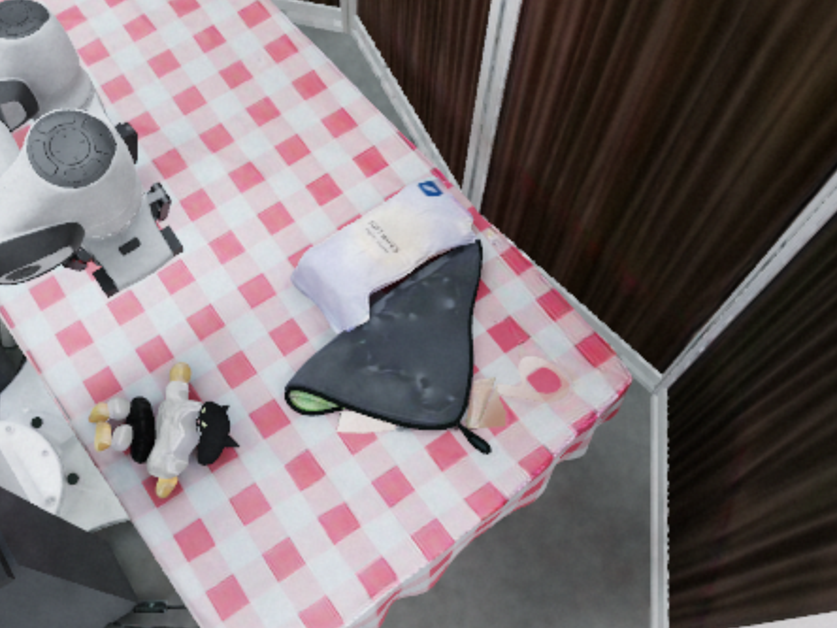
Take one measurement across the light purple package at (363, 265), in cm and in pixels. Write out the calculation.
True size ≈ 24.2 cm
Opposite edges: (313, 303), (455, 198)
Size in the image = √((455 - 313)² + (303 - 198)²) = 177 px
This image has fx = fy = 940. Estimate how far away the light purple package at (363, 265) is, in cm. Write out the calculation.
Distance from the camera = focal length · true size / size in the image = 940 · 24.2 / 177 = 128.5 cm
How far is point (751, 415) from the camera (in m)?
1.356
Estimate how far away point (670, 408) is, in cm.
177.7
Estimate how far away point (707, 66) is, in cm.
117.1
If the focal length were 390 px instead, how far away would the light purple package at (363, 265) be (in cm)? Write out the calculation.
Distance from the camera = focal length · true size / size in the image = 390 · 24.2 / 177 = 53.3 cm
